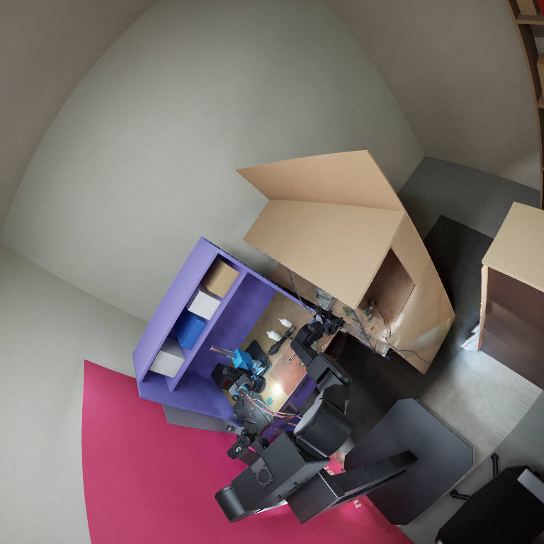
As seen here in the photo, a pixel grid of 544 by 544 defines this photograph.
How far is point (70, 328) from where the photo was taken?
4.038 ft

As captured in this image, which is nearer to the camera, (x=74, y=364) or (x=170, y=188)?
(x=74, y=364)

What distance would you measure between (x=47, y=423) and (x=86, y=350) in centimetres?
55.9

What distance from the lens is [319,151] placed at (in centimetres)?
184.1

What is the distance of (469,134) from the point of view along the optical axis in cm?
152.3

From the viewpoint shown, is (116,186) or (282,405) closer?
(282,405)

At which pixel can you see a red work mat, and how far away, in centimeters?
(291, 377), 132.6 centimeters

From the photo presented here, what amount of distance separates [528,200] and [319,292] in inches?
71.22

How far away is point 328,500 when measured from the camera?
1.706 ft

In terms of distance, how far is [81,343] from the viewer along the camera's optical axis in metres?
1.217

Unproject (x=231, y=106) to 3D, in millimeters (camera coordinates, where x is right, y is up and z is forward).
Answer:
(-250, 1035, 1461)

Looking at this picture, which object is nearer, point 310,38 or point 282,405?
point 282,405

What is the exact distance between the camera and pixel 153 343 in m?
1.202

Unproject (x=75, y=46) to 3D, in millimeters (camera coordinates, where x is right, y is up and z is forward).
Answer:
(-875, 1004, 666)

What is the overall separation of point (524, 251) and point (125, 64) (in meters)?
2.070

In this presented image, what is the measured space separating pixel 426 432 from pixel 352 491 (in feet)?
2.617

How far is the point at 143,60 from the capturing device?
110.6cm

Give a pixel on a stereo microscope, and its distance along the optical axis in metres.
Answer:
(251,363), 1.362 metres

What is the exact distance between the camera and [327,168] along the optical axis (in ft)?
3.149
